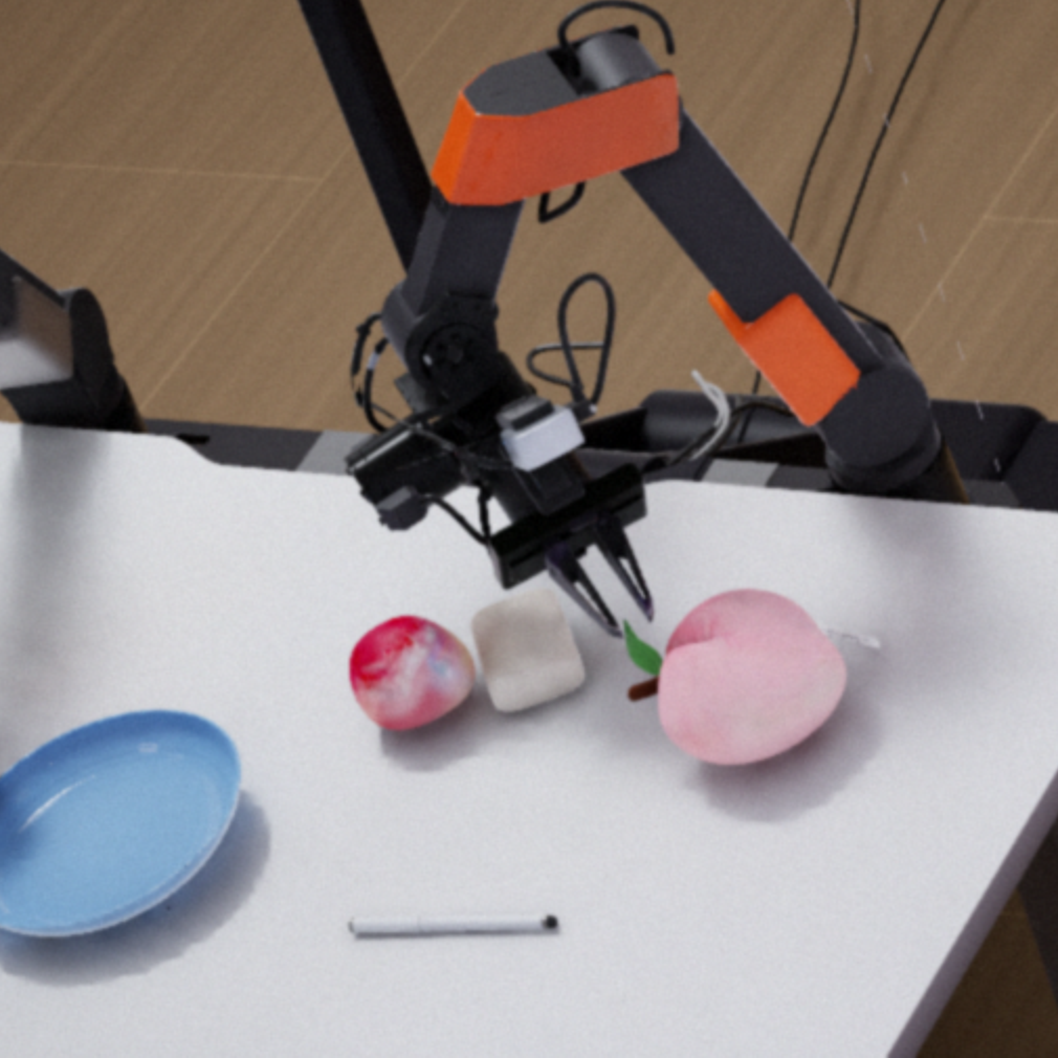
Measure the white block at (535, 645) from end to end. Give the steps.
Real size ≈ 6.0 cm
Edges: (482, 664), (571, 634)
Apparent size = √((571 − 482)² + (664 − 634)²) = 94 px
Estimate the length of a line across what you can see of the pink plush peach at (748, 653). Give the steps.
Real size ≈ 11.1 cm
Edges: (730, 591), (777, 754)
Apparent size = √((777 − 730)² + (754 − 591)²) = 170 px
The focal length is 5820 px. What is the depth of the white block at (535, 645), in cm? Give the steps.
Distance = focal length × real size / apparent size = 5820 × 6.0 / 94 = 371.5 cm
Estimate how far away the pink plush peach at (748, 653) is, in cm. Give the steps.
Distance = focal length × real size / apparent size = 5820 × 11.1 / 170 = 380.0 cm
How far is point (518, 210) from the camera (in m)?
3.62
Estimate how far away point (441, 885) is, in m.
3.61
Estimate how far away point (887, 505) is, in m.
3.79
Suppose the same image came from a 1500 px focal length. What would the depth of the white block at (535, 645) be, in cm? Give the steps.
Distance = focal length × real size / apparent size = 1500 × 6.0 / 94 = 95.7 cm
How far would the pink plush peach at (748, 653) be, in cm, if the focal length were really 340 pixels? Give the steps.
Distance = focal length × real size / apparent size = 340 × 11.1 / 170 = 22.2 cm
